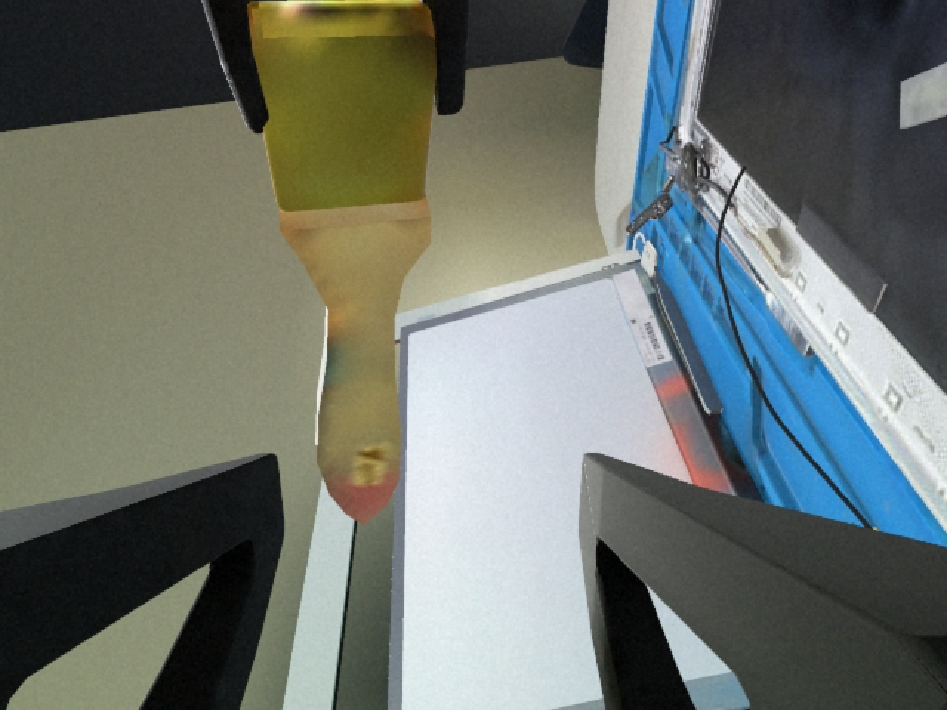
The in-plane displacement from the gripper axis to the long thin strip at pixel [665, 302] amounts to 10.8 cm right and 4.7 cm down.
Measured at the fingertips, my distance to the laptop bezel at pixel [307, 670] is 21.9 cm.
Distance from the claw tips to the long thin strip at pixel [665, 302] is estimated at 29.5 cm.
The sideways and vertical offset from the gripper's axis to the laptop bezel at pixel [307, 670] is 6.1 cm left and 16.3 cm down.
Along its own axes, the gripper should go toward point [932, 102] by 11.7 cm right and 5.5 cm up.
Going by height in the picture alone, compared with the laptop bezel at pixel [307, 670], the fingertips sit higher.
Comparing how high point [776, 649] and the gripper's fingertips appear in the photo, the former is lower.
